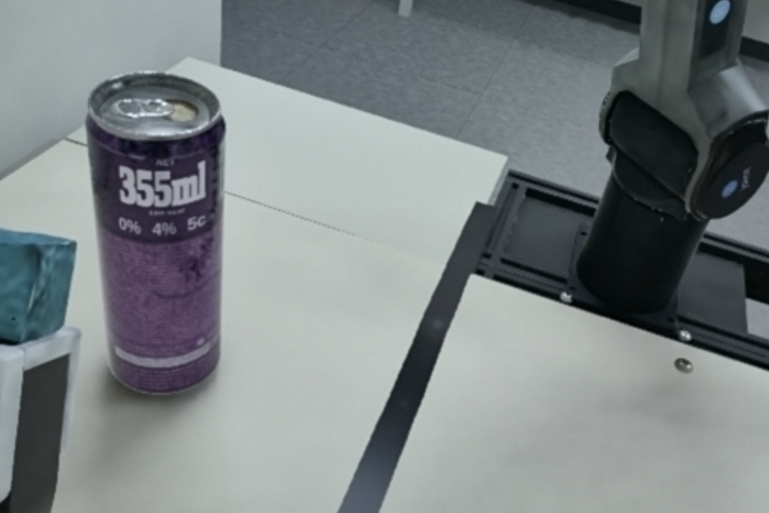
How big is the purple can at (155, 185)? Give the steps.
True size ≈ 16.0 cm
Edges: (155, 71), (155, 394)
Size in the image = 394 - 71 = 323 px
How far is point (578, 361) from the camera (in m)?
0.48
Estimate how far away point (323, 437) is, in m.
0.40
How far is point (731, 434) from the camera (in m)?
0.46
